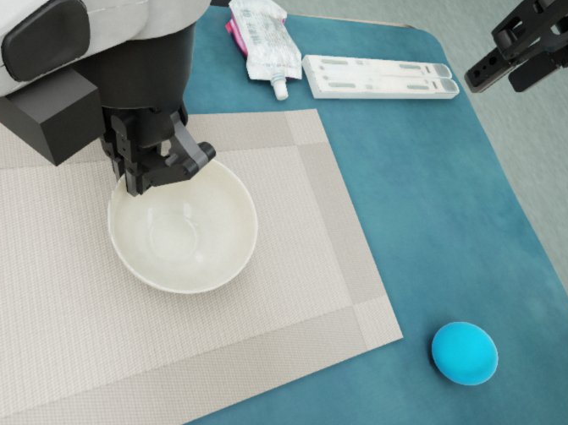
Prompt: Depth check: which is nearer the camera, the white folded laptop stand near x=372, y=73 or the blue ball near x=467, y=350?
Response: the blue ball

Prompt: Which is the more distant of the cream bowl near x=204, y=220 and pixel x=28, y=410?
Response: the cream bowl near x=204, y=220

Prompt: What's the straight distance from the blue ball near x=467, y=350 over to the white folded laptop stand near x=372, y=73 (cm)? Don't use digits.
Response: thirty-eight centimetres

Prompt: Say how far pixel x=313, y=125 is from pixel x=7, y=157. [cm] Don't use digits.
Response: thirty-four centimetres

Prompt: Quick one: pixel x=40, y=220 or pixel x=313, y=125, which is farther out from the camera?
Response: pixel x=313, y=125

